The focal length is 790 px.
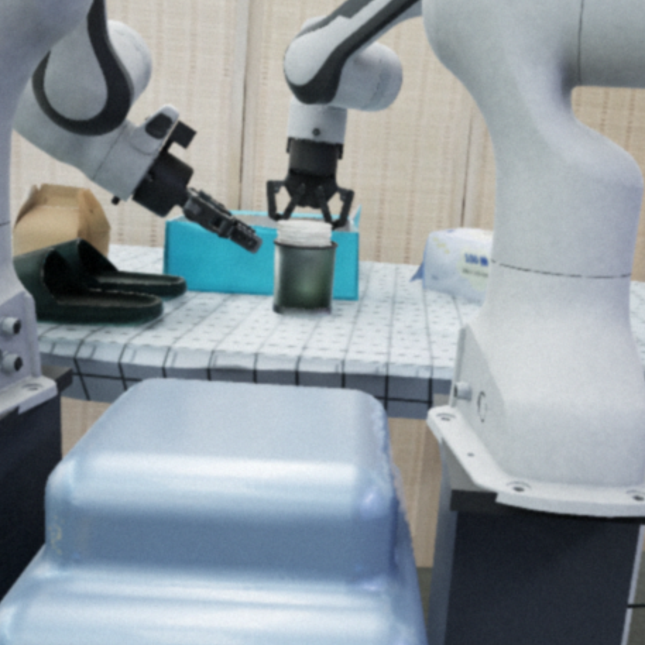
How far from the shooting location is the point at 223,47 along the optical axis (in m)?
1.571

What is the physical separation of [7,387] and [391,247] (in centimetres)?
113.0

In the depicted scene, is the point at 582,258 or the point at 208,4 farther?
the point at 208,4

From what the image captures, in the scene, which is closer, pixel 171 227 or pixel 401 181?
pixel 171 227

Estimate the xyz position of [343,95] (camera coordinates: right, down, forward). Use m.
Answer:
(0.029, -0.307, 1.069)

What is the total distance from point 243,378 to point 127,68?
13.93 inches

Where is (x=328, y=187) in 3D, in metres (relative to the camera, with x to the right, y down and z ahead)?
(0.009, -0.209, 1.221)

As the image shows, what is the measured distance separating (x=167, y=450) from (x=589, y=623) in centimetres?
35.9

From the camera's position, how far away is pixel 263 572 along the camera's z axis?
1.631 feet

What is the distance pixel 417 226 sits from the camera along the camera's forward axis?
168.7 centimetres

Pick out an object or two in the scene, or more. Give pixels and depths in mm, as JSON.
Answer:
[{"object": "dark cylindrical container", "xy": [312, 291], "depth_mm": 1036}]

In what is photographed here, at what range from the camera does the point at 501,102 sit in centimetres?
57.3

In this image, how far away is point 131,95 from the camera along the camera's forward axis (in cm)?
86.1

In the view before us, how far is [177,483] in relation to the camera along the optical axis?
0.494 meters

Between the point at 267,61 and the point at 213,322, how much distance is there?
2.587 feet

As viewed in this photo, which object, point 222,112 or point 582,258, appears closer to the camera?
point 582,258

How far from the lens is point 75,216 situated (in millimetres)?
1224

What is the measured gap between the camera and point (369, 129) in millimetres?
1631
